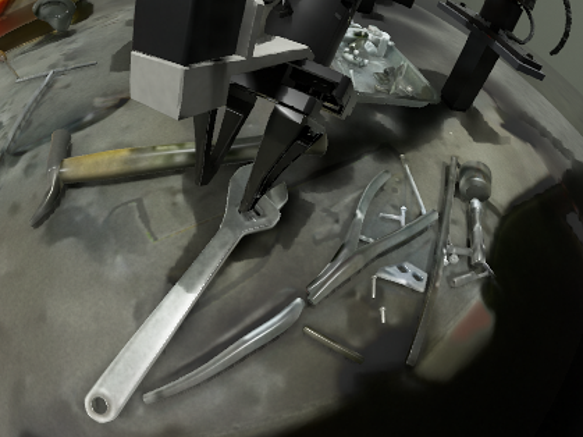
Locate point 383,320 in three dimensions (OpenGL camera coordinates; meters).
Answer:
(0.078, -0.087, -0.236)

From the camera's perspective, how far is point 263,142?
0.160 metres

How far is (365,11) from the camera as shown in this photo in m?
0.687

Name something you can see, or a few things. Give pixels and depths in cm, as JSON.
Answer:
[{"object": "thin brassy rod", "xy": [329, 344], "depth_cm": 21.7}, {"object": "adjustable wrench", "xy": [223, 244], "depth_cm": 24.1}, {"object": "hammer", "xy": [82, 166], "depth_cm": 24.1}, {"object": "flat bar", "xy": [429, 305], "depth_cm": 24.4}, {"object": "pliers", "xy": [323, 285], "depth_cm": 23.5}]

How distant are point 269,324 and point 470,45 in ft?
1.650

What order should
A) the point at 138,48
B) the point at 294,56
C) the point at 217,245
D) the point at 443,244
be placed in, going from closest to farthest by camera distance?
the point at 138,48 < the point at 294,56 < the point at 217,245 < the point at 443,244

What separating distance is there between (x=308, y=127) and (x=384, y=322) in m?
0.173

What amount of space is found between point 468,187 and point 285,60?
29.3 centimetres

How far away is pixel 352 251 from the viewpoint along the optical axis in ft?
0.831

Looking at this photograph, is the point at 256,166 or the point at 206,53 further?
the point at 256,166

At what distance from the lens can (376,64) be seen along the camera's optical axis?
49.1cm

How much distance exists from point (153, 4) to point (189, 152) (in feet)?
0.691

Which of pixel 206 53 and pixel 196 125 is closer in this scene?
pixel 206 53

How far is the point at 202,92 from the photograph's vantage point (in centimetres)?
9.4

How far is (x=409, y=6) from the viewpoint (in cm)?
85.8

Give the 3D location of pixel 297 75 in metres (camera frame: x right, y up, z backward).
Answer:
(0.004, 0.077, -0.148)

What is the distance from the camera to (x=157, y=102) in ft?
0.303

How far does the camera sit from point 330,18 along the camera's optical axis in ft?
0.468
